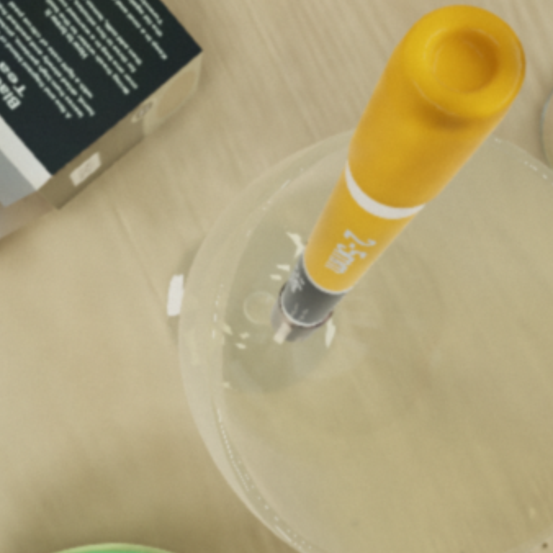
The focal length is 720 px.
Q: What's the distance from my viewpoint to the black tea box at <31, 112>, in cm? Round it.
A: approx. 25 cm
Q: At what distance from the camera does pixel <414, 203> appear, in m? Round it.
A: approx. 0.11 m
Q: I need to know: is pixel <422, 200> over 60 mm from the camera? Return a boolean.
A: true
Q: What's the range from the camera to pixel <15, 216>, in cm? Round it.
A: approx. 30 cm
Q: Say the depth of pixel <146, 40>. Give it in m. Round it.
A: approx. 0.26 m
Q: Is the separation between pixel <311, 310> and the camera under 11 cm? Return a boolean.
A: false
